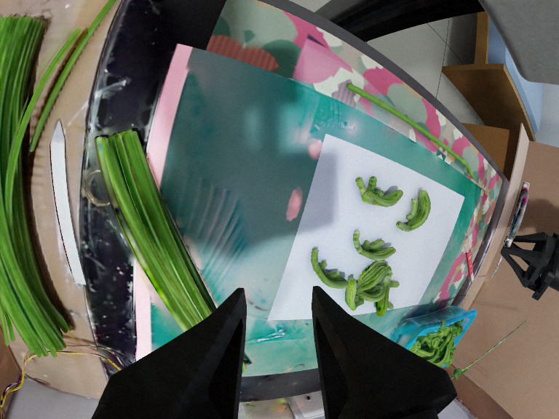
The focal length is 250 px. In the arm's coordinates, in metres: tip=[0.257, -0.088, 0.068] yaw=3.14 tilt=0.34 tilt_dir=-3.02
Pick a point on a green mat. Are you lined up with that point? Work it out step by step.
Green mat: at (244, 205)
Going straight down, the gripper lands at: (234, 215)
Error right in the image: about 0.010 m
Error up in the image: about 0.008 m
Image right, in the arm's axes = (cos(yaw), sin(yaw)) = (cos(3.14), sin(3.14)) = (-1.000, 0.002)
Image up, in the arm's axes = (-sin(yaw), cos(yaw)) = (-0.002, -1.000)
Move = error right * image right + error up * image up = 0.010 * (-1.000, 0.002) + 0.008 * (-0.002, -1.000) = (-0.010, -0.008) m
Target = tip + move = (0.257, -0.088) + (-0.010, -0.008) = (0.247, -0.096) m
Distance to move = sqrt((-0.010)^2 + (-0.008)^2) = 0.013 m
Lined up (within 0.02 m)? 0.013 < 0.02, so yes
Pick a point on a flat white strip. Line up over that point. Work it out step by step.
Flat white strip: at (59, 138)
Going straight down, the gripper lands at: (234, 215)
Error right in the image: about -0.141 m
Error up in the image: about 0.089 m
Image right, in the arm's axes = (cos(yaw), sin(yaw)) = (cos(3.14), sin(3.14)) = (-1.000, 0.002)
Image up, in the arm's axes = (-sin(yaw), cos(yaw)) = (-0.002, -1.000)
Move = error right * image right + error up * image up = -0.141 * (-1.000, 0.002) + 0.089 * (-0.002, -1.000) = (0.141, -0.089) m
Target = tip + move = (0.257, -0.088) + (0.141, -0.089) = (0.398, -0.177) m
Distance to move = sqrt(0.141^2 + (-0.089)^2) = 0.167 m
Lined up before moving (within 0.02 m)? 0.167 >= 0.02, so no
